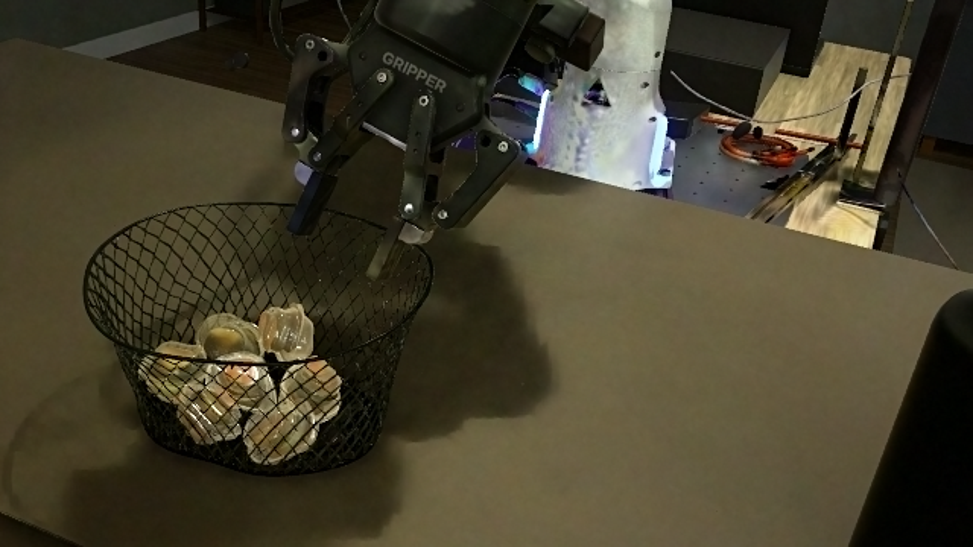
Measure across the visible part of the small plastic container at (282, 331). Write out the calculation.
Actual size ≈ 3.6 cm
Edges: (258, 331), (314, 331)
Apparent size = 314 - 258 = 56 px
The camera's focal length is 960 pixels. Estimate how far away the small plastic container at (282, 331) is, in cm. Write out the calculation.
Depth = focal length × actual size / apparent size = 960 × 3.6 / 56 = 61.7 cm
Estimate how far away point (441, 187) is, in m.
0.96
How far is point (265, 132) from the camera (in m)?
1.04
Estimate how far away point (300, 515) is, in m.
0.55
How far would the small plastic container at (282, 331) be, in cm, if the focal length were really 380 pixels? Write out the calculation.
Depth = focal length × actual size / apparent size = 380 × 3.6 / 56 = 24.4 cm
